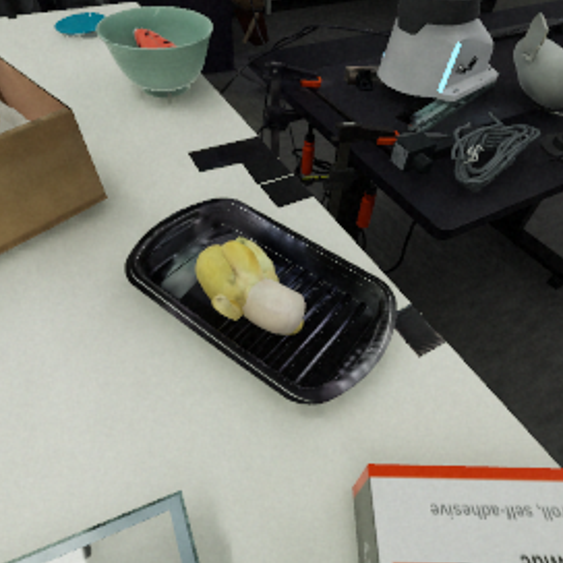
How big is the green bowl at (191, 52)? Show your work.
Real size ~ 13.5 cm
Opposite edges: (109, 51), (206, 51)
Size in the image = 206 - 109 = 97 px
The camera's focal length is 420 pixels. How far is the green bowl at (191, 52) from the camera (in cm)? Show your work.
Distance = focal length * real size / size in the image = 420 * 13.5 / 97 = 58.5 cm
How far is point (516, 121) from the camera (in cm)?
75.9
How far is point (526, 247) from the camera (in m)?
1.48
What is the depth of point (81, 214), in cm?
47.8
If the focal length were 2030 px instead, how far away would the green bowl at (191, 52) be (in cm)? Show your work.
Distance = focal length * real size / size in the image = 2030 * 13.5 / 97 = 282.5 cm
